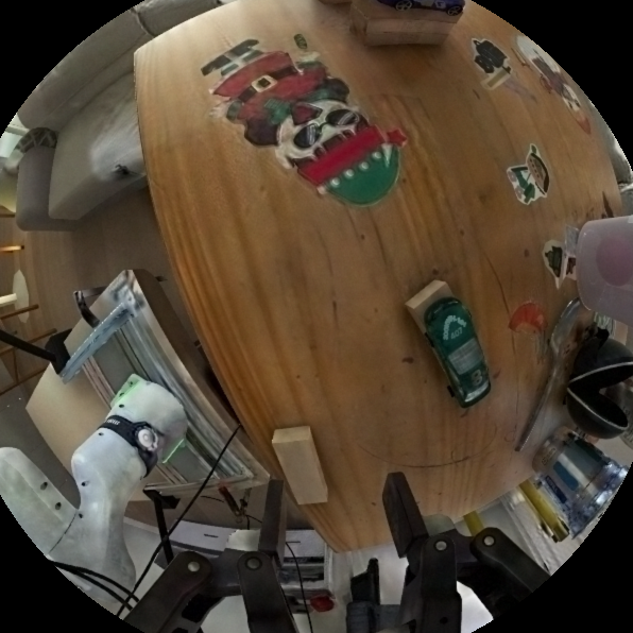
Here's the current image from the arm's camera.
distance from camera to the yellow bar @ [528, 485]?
I'd estimate 733 mm.
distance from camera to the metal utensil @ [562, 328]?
I'd estimate 139 mm.
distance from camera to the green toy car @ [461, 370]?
I'd estimate 112 mm.
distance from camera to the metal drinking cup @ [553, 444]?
I'd estimate 156 mm.
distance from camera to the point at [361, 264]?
I'd estimate 133 mm.
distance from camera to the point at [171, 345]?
I'd estimate 444 mm.
